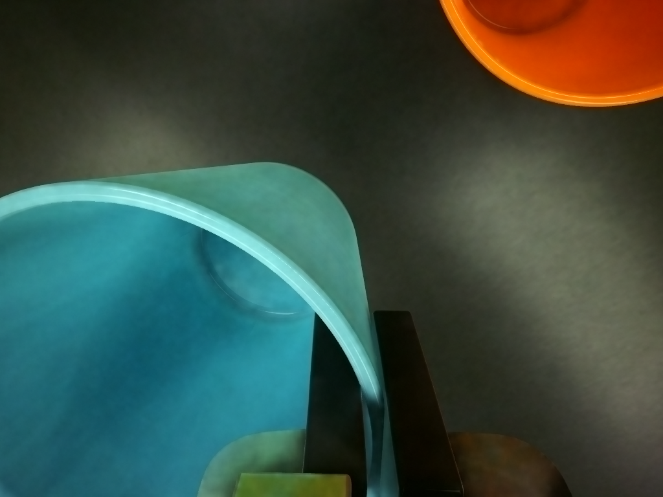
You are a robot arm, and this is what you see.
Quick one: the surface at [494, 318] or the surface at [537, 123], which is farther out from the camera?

the surface at [494, 318]

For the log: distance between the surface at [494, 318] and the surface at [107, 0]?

around 22.0 cm

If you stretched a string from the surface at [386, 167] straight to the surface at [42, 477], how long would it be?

around 15.4 cm

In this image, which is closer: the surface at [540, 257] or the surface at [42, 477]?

the surface at [42, 477]

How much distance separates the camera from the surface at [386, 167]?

around 19.1 cm

